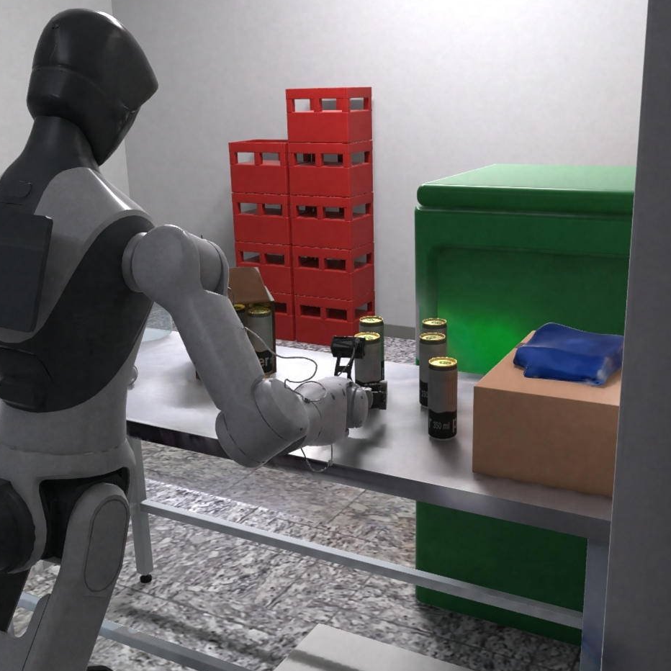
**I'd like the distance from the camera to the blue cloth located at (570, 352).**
Approx. 1.57 meters

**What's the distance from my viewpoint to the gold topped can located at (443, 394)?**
Approx. 1.66 meters

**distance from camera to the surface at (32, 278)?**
Approx. 1.28 meters

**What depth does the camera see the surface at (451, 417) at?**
Approx. 1.68 meters

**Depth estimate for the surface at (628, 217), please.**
Approx. 2.06 meters

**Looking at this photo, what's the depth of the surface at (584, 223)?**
Approx. 2.09 meters

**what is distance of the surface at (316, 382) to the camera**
Approx. 1.45 meters

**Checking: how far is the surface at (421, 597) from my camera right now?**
Approx. 2.62 meters

